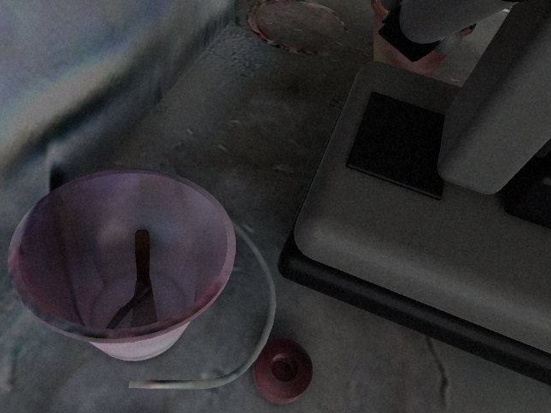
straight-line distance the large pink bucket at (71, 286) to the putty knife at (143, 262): 4.2 inches
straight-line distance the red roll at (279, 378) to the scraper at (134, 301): 9.8 inches
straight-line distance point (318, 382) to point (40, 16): 26.0 inches
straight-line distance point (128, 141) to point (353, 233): 21.7 inches
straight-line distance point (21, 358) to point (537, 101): 30.0 inches
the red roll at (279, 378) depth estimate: 24.2 inches
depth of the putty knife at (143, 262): 24.2 inches
